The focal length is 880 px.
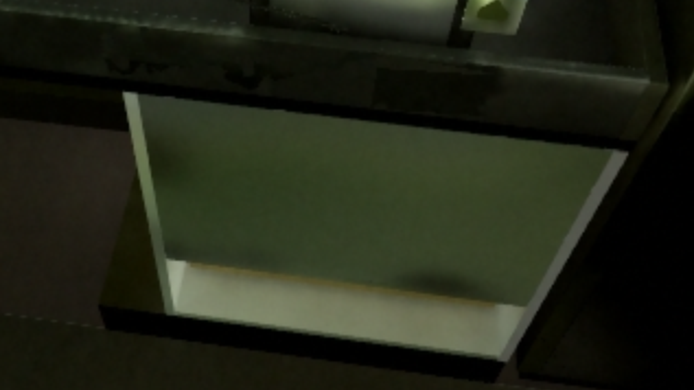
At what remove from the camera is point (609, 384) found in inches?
74.10

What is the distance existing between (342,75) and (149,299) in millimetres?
867

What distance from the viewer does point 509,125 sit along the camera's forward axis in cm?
117.7

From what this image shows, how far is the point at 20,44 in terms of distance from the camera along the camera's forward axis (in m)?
1.121

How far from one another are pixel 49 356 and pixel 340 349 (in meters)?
0.611

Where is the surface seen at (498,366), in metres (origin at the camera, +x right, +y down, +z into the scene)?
(0.297, 0.340, 1.821)

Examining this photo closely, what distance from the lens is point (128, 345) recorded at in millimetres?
1865

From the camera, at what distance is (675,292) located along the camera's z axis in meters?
1.500

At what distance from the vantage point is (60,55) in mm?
1133

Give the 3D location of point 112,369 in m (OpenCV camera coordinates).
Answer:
(-0.490, 0.362, 1.834)

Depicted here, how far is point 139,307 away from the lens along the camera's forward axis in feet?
5.853

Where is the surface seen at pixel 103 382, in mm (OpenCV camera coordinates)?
(-503, 386, 1818)

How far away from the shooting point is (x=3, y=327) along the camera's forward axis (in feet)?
6.101

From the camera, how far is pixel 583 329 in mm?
1644

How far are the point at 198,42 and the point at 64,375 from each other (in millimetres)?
1005
